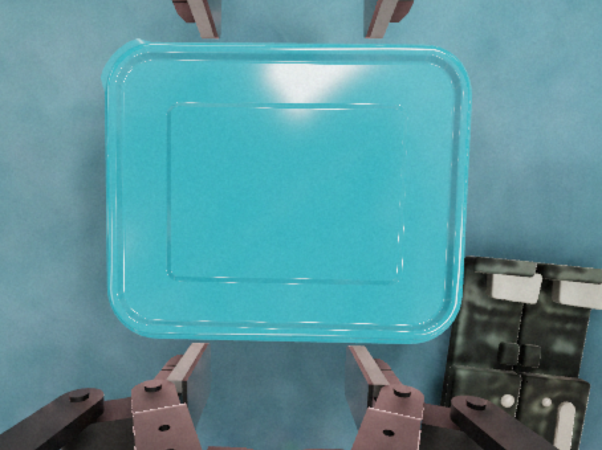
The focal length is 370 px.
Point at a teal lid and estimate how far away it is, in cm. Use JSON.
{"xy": [360, 195], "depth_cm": 14.3}
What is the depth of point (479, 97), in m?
0.171
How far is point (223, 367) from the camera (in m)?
0.186
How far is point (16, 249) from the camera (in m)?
0.183
